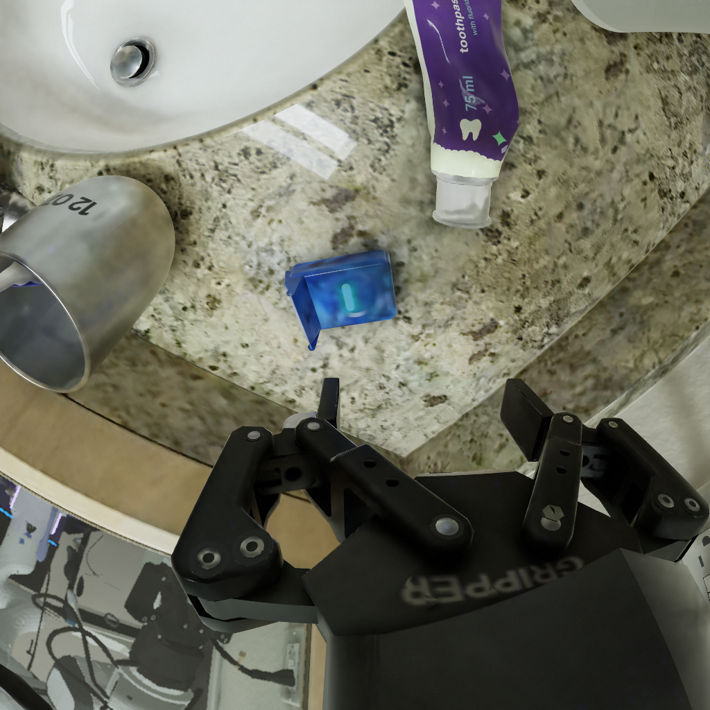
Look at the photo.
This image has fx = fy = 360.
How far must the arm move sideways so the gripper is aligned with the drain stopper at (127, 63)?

Lining my fingers up with the drain stopper at (127, 63) takes a sideways move of 24.8 cm to the left.

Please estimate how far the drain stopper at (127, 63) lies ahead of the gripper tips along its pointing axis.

The gripper's remaining advance to be level with the drain stopper at (127, 63) is 15.1 cm.

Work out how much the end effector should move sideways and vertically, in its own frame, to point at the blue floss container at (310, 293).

Aligning the claw with the blue floss container at (310, 293) in the gripper frame takes 5.7 cm to the left and 3.3 cm up.

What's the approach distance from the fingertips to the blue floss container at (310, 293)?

Moving straight along its axis, the tool tip reaches the level of the blue floss container at (310, 293) after 5.7 cm.

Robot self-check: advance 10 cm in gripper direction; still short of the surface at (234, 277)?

no

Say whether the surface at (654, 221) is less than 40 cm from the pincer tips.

yes

